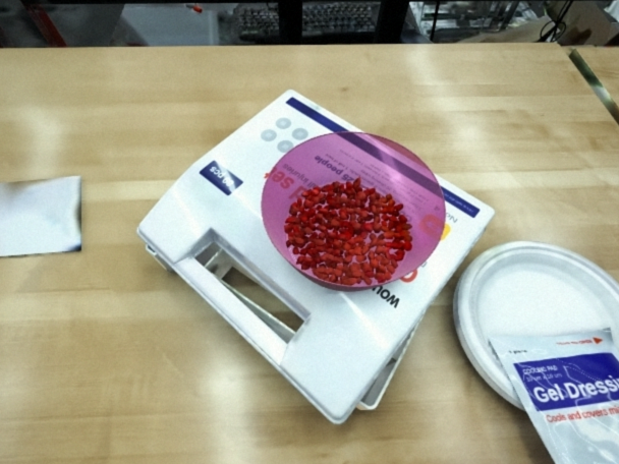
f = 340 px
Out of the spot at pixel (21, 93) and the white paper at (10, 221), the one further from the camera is the spot at pixel (21, 93).
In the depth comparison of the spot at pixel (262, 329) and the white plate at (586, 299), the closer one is the spot at pixel (262, 329).
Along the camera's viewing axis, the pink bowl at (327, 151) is 262 mm out.
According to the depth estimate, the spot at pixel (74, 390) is 265 mm from the camera.
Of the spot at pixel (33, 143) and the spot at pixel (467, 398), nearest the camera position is the spot at pixel (467, 398).
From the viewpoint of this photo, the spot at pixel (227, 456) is 247 mm away.
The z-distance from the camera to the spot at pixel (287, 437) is 255 mm.
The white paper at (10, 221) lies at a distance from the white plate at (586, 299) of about 564 mm.
